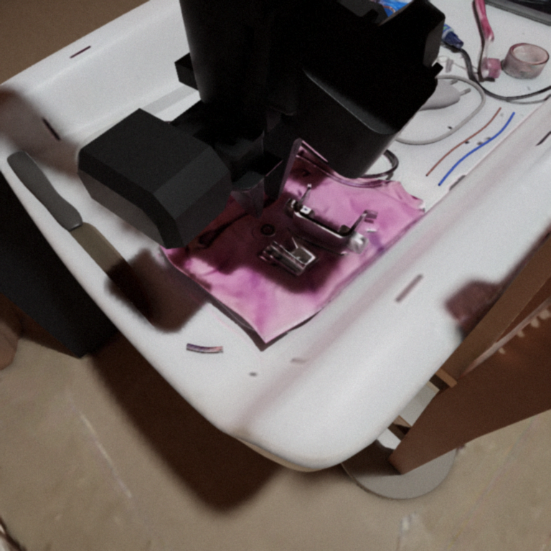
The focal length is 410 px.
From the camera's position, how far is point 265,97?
16.8 cm

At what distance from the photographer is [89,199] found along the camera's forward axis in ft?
1.085

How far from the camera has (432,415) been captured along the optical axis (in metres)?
0.413

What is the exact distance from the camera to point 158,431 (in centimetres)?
79.3

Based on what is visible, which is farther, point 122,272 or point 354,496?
point 354,496

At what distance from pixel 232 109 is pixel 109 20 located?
1.713 metres

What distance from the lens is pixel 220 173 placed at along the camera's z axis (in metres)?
0.173

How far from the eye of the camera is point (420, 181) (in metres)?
0.354

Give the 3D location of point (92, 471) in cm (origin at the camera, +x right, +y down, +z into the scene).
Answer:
(-34.1, 36.5, 76.5)

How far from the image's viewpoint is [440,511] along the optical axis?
697 millimetres

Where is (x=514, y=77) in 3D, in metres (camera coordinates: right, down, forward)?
(0.250, -0.206, 0.429)

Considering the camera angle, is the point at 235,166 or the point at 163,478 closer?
the point at 235,166

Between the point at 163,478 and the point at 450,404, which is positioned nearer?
the point at 450,404

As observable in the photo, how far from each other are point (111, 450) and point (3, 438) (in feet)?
0.735

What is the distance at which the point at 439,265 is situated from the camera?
0.228m

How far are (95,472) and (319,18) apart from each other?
839 millimetres

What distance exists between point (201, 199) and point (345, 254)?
151mm
